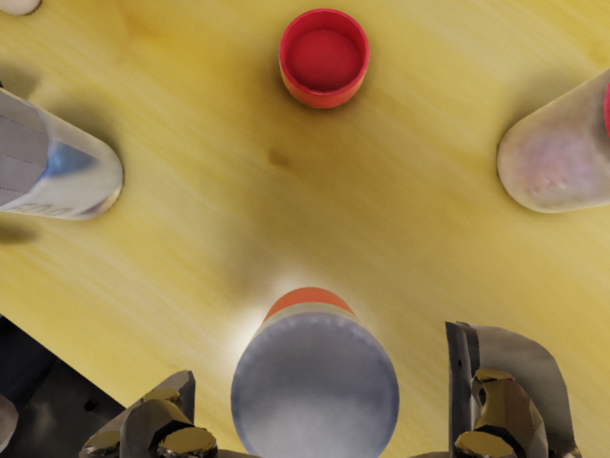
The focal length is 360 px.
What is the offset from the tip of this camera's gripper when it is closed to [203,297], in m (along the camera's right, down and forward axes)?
(-0.066, -0.017, 0.086)

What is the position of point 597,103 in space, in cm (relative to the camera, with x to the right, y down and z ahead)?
(12.2, -5.2, 14.9)

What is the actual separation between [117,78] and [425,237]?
0.717 feet

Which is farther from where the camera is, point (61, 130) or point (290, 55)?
point (290, 55)

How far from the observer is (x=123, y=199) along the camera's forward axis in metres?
0.223

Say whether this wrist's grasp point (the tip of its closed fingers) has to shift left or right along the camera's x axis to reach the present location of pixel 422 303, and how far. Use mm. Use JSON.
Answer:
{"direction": "right", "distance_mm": 68}

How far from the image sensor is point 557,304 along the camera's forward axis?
21.9 cm

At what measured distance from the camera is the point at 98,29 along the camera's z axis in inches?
9.01

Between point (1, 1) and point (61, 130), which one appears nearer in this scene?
point (61, 130)

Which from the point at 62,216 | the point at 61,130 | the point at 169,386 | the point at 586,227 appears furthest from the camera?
the point at 586,227

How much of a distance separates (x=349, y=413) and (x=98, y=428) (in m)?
0.632

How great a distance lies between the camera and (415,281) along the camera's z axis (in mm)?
220

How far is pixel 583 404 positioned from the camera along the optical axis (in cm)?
21.5

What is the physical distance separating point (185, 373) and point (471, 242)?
180 mm

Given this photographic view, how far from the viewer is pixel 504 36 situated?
0.229 meters

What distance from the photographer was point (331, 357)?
0.122m

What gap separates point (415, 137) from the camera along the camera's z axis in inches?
8.86

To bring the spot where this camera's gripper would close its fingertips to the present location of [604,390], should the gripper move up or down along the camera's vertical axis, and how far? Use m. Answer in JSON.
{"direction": "down", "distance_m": 0.038}

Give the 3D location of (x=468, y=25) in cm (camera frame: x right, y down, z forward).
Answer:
(10.5, -13.1, 22.9)

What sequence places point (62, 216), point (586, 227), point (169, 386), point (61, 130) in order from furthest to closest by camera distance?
point (586, 227)
point (62, 216)
point (61, 130)
point (169, 386)

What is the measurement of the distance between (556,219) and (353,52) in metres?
0.164

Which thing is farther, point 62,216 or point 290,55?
point 290,55

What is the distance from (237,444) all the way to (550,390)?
0.188 metres

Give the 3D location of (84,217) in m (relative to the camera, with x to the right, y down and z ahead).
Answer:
(-0.131, -0.007, 0.213)

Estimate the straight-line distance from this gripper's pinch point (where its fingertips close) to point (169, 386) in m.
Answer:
0.053

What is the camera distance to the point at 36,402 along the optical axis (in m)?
0.575

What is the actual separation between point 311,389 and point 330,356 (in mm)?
13
